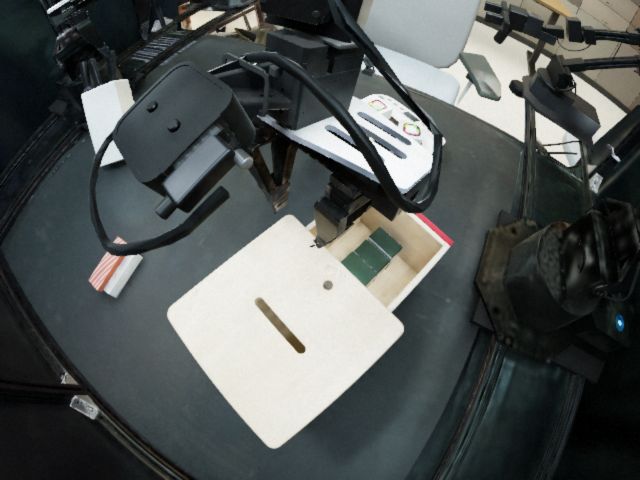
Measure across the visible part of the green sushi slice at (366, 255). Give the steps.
Actual size ≈ 3.9 cm
Endpoints: (358, 247), (382, 271)
Apparent size = √((382 − 358)² + (271 − 247)²) = 34 px
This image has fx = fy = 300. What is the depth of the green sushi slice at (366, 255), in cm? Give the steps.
Depth = focal length × actual size ÷ apparent size = 300 × 3.9 ÷ 34 = 34.4 cm
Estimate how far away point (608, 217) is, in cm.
21.6
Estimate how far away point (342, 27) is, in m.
0.090
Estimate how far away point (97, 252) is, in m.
0.375
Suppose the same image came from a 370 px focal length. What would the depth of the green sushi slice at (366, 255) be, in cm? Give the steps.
Depth = focal length × actual size ÷ apparent size = 370 × 3.9 ÷ 34 = 42.4 cm
